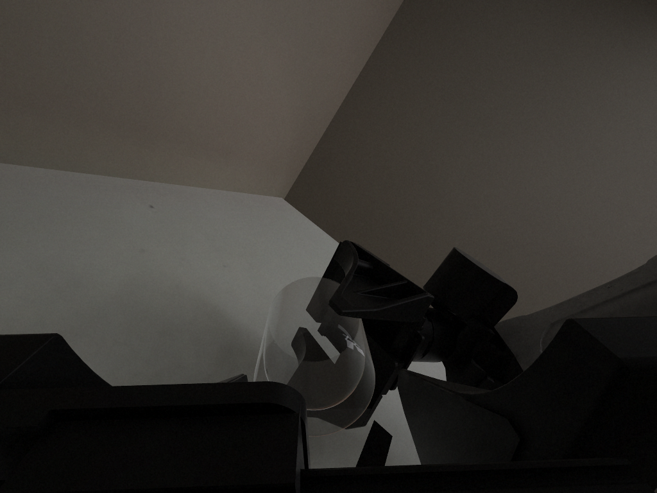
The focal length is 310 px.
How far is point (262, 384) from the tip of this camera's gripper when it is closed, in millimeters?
124

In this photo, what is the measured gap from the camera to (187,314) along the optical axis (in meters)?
0.354

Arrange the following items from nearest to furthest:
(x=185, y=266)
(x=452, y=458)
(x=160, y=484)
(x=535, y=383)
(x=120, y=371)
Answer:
(x=160, y=484)
(x=535, y=383)
(x=452, y=458)
(x=120, y=371)
(x=185, y=266)

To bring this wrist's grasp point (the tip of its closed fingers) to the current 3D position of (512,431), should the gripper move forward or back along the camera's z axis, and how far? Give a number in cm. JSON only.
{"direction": "back", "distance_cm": 8.8}

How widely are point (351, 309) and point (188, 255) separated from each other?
35.1cm

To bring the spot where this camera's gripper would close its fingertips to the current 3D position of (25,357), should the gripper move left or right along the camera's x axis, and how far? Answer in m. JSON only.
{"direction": "left", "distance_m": 0.041}

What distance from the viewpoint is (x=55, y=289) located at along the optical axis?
0.286 meters

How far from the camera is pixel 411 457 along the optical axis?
1.207 ft

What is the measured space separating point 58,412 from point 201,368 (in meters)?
0.301

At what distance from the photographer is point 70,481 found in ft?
0.102

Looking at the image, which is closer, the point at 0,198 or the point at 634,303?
the point at 634,303

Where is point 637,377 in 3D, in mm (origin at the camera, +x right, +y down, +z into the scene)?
(43, 18, 43)

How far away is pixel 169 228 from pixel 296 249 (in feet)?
0.944

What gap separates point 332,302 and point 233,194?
662 mm

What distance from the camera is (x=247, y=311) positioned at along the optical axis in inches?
16.56

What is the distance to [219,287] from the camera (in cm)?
42.9

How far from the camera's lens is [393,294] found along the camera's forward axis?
0.227m

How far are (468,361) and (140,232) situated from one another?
434 mm

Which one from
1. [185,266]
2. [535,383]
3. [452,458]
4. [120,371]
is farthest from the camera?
[185,266]

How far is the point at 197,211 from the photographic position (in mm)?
583

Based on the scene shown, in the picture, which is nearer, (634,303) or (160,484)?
(160,484)

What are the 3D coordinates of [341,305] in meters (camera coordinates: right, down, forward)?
(0.007, 0.033, 0.176)

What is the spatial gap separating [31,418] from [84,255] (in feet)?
1.254

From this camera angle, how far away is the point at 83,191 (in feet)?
1.420

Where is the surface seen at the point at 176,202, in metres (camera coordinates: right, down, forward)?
(-0.276, -0.080, 0.565)

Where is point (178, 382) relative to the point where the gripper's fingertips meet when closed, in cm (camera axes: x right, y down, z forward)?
(-13.2, 5.7, 12.5)

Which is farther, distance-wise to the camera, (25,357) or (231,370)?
(231,370)
